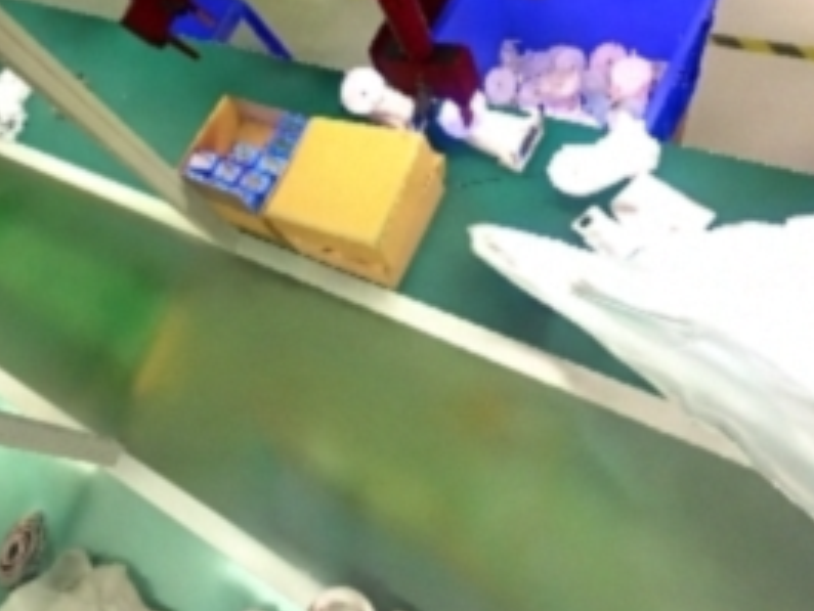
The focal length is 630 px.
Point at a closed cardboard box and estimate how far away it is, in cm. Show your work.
Location: (336, 185)
Endpoints: (292, 160), (416, 208)
Apparent span = √((416 - 292)² + (208 - 160)²) = 133 px
Physical span ≈ 22.6 cm
Depth = focal length · physical span / apparent span = 630 · 22.6 / 133 = 107.1 cm
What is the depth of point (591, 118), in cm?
141.8
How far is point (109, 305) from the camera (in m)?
1.262
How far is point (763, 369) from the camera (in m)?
0.705
